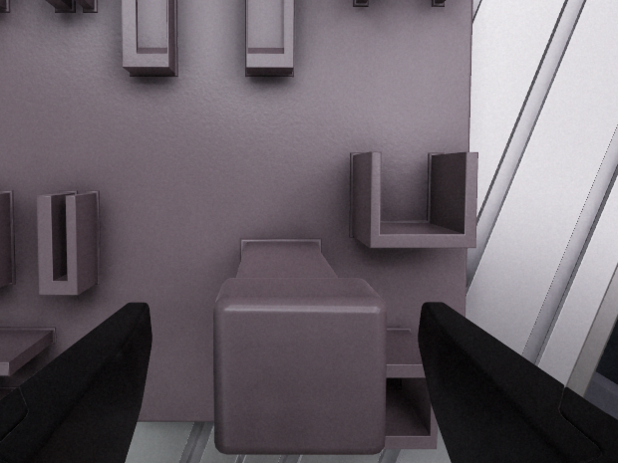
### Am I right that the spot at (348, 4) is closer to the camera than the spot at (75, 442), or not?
No

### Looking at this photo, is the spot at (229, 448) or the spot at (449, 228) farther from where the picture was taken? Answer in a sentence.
That would be the spot at (449, 228).

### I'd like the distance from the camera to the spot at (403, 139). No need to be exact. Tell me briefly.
23 cm or so.

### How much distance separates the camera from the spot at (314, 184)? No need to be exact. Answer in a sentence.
The spot at (314, 184) sits about 23 cm away.

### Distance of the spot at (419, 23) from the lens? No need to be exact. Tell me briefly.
23 cm from the camera.

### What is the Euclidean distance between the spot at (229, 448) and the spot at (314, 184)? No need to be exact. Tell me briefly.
Around 15 cm.

